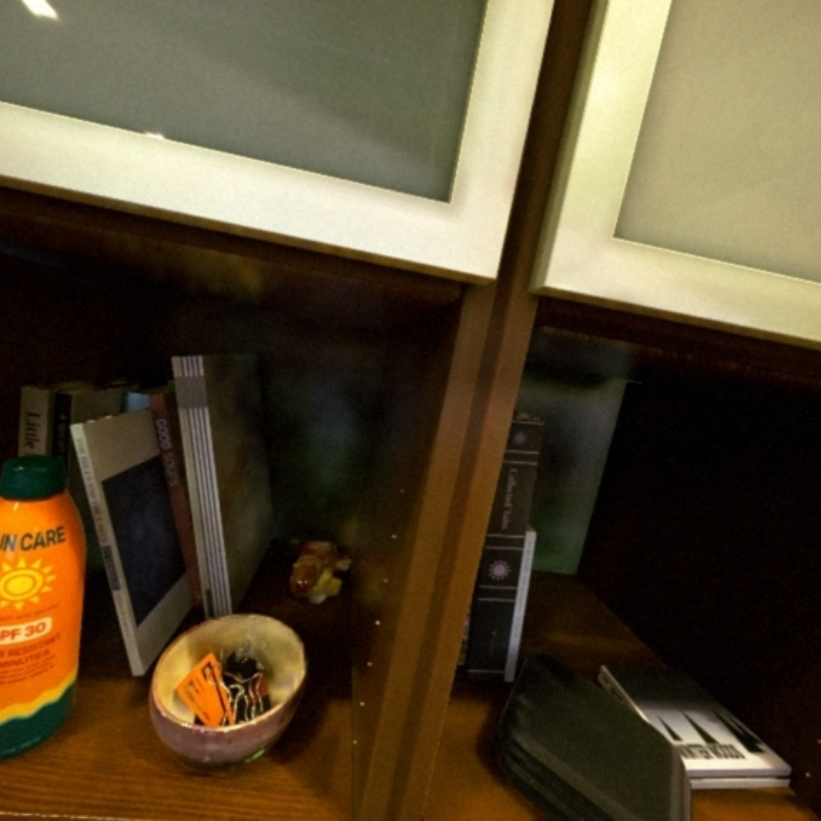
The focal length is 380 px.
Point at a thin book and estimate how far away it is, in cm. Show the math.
Pixel: (126, 518)
Endpoints: (109, 416), (166, 642)
Apparent size = sqrt((166 - 109)**2 + (642 - 416)**2) = 233 px
Physical size ~ 21.5 cm
Depth = focal length * physical size / apparent size = 380 * 21.5 / 233 = 35.1 cm
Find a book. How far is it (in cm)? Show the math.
Pixel: (223, 542)
Endpoints: (214, 355), (241, 599)
Apparent size = sqrt((241 - 214)**2 + (599 - 355)**2) = 245 px
Physical size ~ 26.7 cm
Depth = focal length * physical size / apparent size = 380 * 26.7 / 245 = 41.4 cm
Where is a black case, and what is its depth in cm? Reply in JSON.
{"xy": [605, 750], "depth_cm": 28.1}
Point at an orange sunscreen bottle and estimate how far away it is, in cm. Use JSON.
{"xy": [4, 565], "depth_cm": 22.8}
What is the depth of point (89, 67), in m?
0.159
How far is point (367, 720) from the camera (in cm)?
27.0
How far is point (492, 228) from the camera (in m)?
0.175
